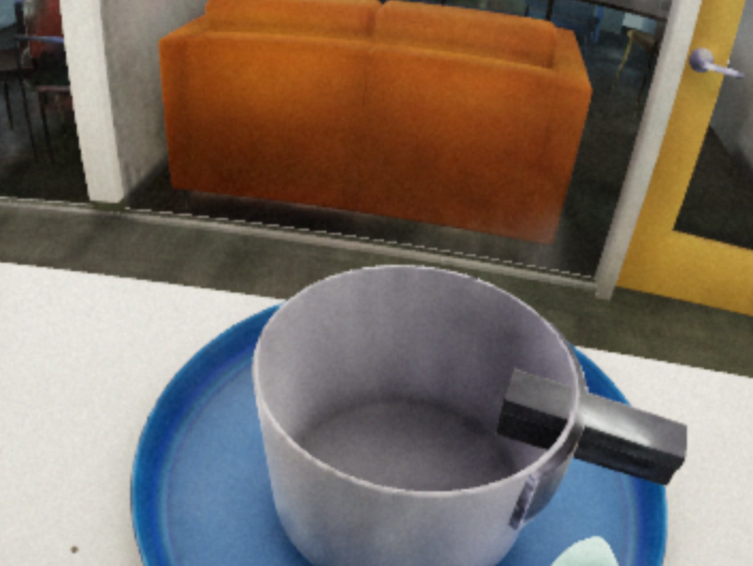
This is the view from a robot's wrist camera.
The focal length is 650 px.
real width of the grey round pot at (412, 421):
13 cm
